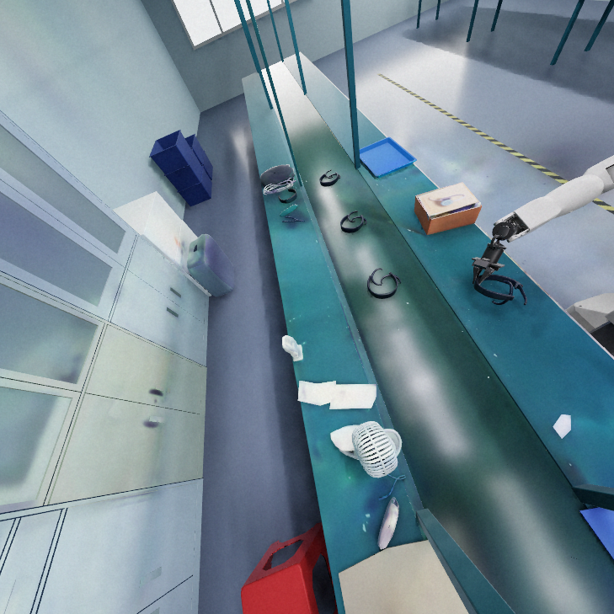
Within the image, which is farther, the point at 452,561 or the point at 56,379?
the point at 56,379

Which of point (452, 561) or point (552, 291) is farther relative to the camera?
point (552, 291)

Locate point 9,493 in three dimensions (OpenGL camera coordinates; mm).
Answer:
(-1029, -647, -777)

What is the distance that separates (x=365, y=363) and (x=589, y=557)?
741 millimetres

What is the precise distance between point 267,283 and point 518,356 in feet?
6.67

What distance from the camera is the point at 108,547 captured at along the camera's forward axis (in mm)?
963

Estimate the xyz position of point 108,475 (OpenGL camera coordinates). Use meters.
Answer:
(-0.938, -0.799, -1.059)

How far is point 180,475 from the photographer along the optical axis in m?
1.43

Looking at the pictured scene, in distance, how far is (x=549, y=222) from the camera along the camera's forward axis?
191.4cm

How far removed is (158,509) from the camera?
1.22 meters

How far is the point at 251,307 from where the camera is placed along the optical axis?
2.30 meters

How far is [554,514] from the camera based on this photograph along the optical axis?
61.4cm

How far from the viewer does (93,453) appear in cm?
103.6

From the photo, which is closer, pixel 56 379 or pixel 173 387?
pixel 56 379

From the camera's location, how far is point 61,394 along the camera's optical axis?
1.00 metres

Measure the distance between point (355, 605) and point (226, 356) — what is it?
1.74m

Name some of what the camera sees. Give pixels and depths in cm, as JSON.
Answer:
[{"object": "headset box", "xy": [457, 192], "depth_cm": 118.6}, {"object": "orange cardboard box", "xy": [469, 218], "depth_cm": 116.3}, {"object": "white sheets", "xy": [314, 392], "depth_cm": 95.1}, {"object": "teal upright post", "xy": [478, 602], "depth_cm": 26.8}]

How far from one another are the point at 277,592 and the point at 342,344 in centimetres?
103.9
